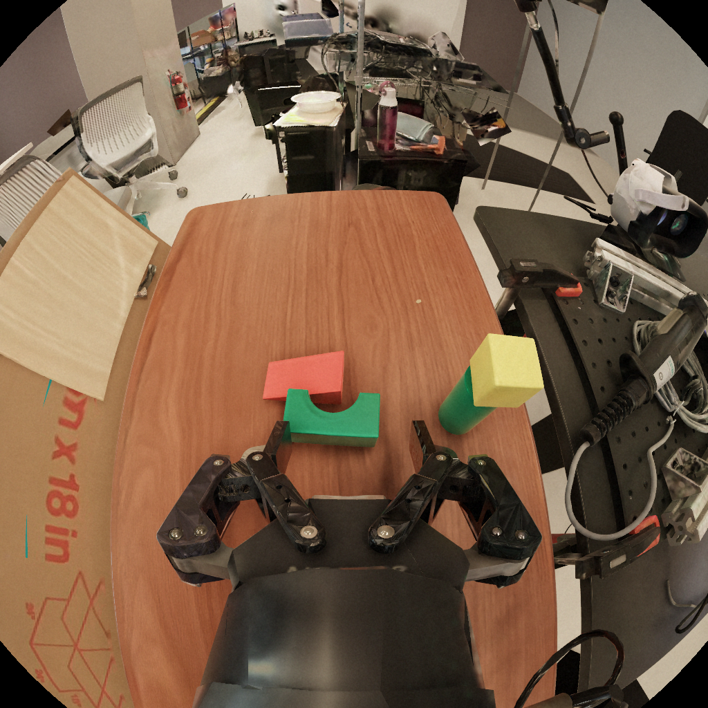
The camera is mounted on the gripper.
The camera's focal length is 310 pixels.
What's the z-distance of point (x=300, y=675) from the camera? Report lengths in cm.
The estimated depth of point (x=300, y=675) from the camera is 3.5 centimetres.
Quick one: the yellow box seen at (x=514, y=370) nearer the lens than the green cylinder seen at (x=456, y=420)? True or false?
true
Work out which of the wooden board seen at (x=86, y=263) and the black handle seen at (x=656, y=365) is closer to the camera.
Out of the wooden board seen at (x=86, y=263) and the black handle seen at (x=656, y=365), closest to the camera is the black handle.
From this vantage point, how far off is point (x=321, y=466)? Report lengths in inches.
The distance from the camera to point (x=321, y=466) is 8.0 inches.
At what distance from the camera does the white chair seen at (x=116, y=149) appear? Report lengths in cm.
Seen from the camera, the white chair seen at (x=116, y=149) lies at a depth of 109.6 centimetres.
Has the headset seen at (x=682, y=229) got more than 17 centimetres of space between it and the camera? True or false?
true
